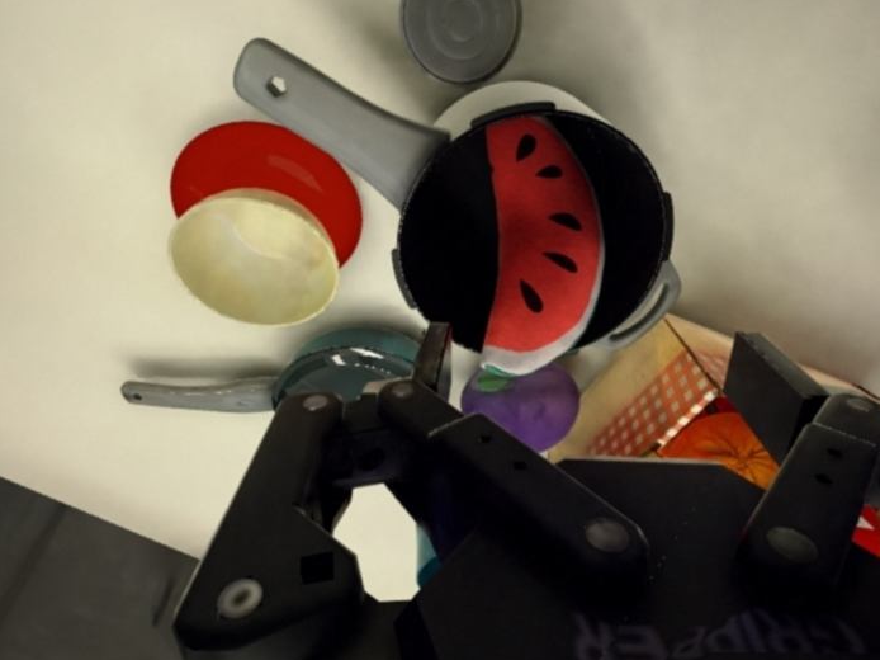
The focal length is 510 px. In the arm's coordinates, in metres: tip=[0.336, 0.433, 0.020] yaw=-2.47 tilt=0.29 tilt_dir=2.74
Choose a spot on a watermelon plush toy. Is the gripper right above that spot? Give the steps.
Watermelon plush toy: at (545, 273)
Where the gripper would land: (542, 240)
Gap right in the image ≈ -0.001 m
Gap up in the image ≈ -0.008 m
Image right, in the arm's axes = (cos(yaw), sin(yaw)) = (cos(-2.47), sin(-2.47)) = (-0.783, -0.622)
Image up, in the arm's axes = (-sin(yaw), cos(yaw)) = (0.622, -0.783)
Move = gap right × image right + gap up × image up = -0.001 × (-0.783, -0.622) + (-0.008) × (0.622, -0.783) = (-0.004, 0.007) m
Goal = tip + move = (0.336, 0.433) + (-0.004, 0.007) = (0.332, 0.440) m
Distance to move = √((-0.004)² + 0.007²) = 0.008 m
Lined up (within 0.02 m)? 0.008 < 0.02, so yes
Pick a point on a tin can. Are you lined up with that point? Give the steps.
Tin can: at (450, 29)
Where the gripper would land: (542, 240)
Gap right in the image ≈ -0.037 m
Gap up in the image ≈ 0.079 m
Image right, in the arm's axes = (cos(yaw), sin(yaw)) = (cos(-2.47), sin(-2.47)) = (-0.783, -0.622)
Image up, in the arm's axes = (-sin(yaw), cos(yaw)) = (0.622, -0.783)
Move = gap right × image right + gap up × image up = -0.037 × (-0.783, -0.622) + 0.079 × (0.622, -0.783) = (0.078, -0.039) m
Goal = tip + move = (0.336, 0.433) + (0.078, -0.039) = (0.414, 0.394) m
Distance to move = √(0.078² + (-0.039)²) = 0.087 m
Lined up (within 0.02 m)? 0.087 ≥ 0.02, so no
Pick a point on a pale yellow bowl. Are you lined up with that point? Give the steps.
Pale yellow bowl: at (245, 239)
Where the gripper would land: (542, 240)
Gap right in the image ≈ -0.152 m
Gap up in the image ≈ -0.030 m
Image right, in the arm's axes = (cos(yaw), sin(yaw)) = (cos(-2.47), sin(-2.47)) = (-0.783, -0.622)
Image up, in the arm's axes = (-sin(yaw), cos(yaw)) = (0.622, -0.783)
Move = gap right × image right + gap up × image up = -0.152 × (-0.783, -0.622) + (-0.030) × (0.622, -0.783) = (0.100, 0.118) m
Goal = tip + move = (0.336, 0.433) + (0.100, 0.118) = (0.436, 0.551) m
Distance to move = √(0.100² + 0.118²) = 0.155 m
Lined up (within 0.02 m)? 0.155 ≥ 0.02, so no
